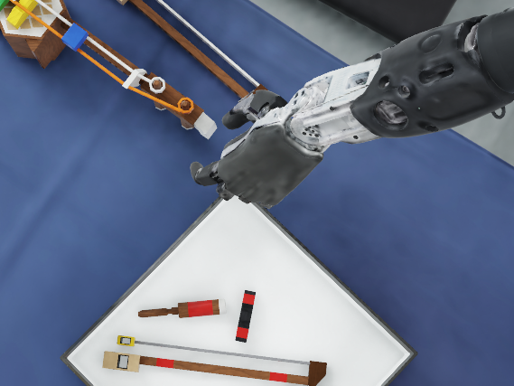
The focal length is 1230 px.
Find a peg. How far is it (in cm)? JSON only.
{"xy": [193, 308], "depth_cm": 130.9}
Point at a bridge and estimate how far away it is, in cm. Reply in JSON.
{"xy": [247, 319], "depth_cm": 130.0}
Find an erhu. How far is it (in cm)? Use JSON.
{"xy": [41, 41], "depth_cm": 131.1}
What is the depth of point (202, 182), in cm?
121.4
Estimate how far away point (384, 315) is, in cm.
131.5
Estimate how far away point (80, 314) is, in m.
1.334
